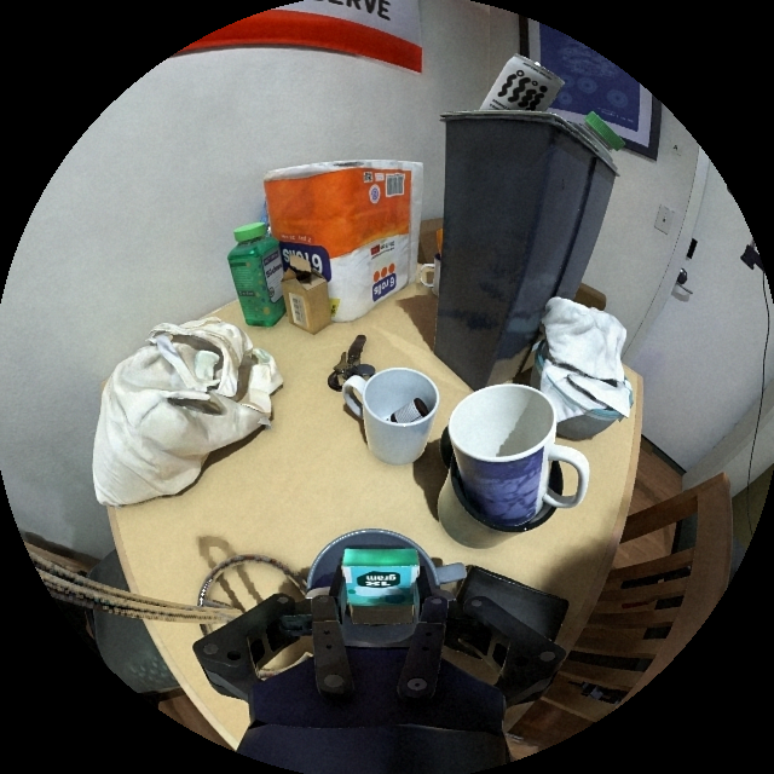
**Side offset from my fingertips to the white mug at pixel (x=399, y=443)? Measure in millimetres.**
16 to the right

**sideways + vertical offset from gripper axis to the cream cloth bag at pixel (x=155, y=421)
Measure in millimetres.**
222 to the left, 95 up

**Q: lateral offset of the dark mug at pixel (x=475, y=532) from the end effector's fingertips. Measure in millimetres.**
77 to the right

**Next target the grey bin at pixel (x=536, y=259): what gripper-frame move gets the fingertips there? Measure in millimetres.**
154 to the right, 260 up, 44 forward

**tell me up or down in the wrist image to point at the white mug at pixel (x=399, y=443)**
up

